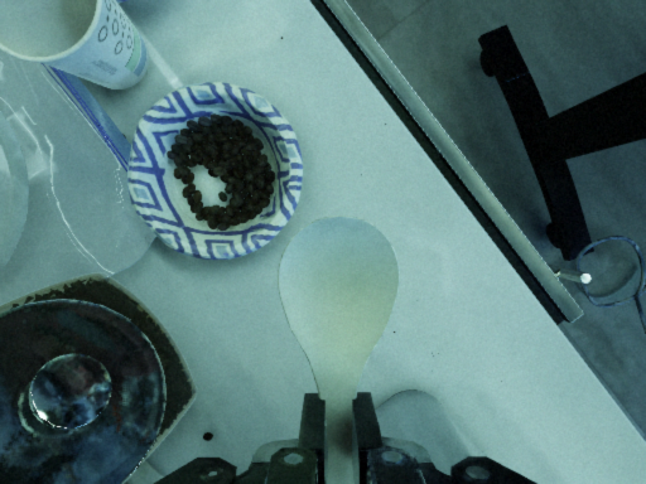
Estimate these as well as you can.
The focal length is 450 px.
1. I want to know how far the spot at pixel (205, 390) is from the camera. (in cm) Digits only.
42.9
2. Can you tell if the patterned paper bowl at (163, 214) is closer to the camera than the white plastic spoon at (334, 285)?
Nope.
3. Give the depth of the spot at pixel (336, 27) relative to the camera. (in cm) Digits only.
46.7
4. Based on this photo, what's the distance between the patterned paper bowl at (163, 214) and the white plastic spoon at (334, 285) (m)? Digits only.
0.295
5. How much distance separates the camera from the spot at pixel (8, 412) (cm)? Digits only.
25.0
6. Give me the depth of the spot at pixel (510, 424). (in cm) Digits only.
42.4
